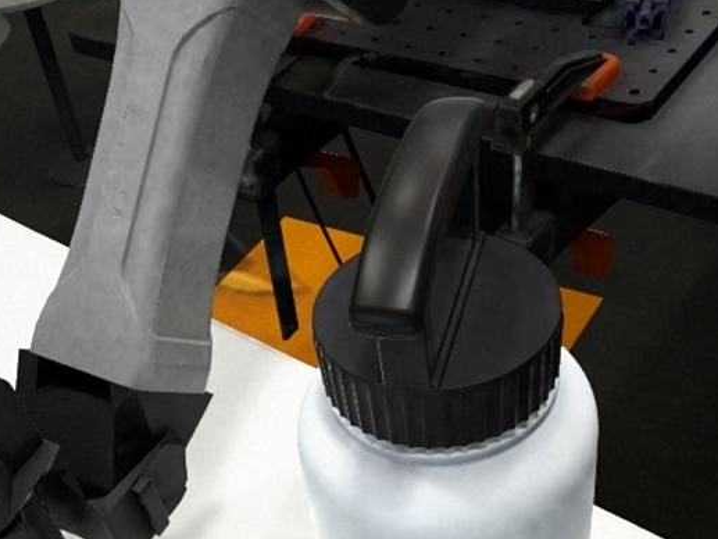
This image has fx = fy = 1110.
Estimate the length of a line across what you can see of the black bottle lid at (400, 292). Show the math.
Real span: about 6.5 cm
Edges: (311, 326), (522, 247)
Span in the image = sqrt((522 - 311)^2 + (326 - 247)^2) = 225 px
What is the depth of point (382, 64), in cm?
70.9
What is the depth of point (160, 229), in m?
0.45
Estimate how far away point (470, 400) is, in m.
0.28
